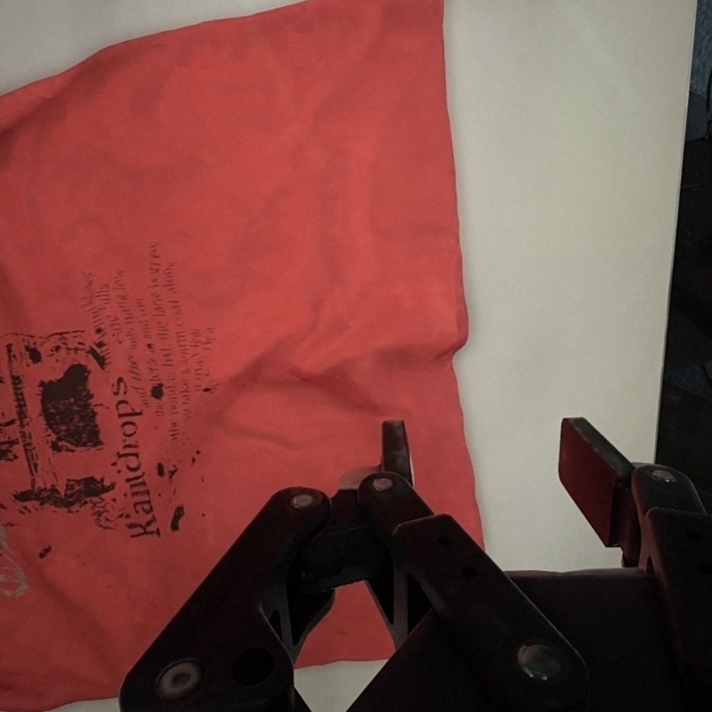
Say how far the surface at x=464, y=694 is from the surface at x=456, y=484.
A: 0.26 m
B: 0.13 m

A

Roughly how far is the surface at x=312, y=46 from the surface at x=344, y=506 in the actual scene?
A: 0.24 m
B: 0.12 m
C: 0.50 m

A

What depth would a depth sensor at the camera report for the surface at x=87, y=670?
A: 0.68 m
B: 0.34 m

B

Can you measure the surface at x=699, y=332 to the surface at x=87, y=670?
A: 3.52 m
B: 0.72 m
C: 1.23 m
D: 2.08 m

B

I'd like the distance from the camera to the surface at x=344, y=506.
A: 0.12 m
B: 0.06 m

A

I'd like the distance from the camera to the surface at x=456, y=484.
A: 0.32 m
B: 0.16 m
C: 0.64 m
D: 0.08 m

A

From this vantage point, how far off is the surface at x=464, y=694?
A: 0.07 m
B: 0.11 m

A

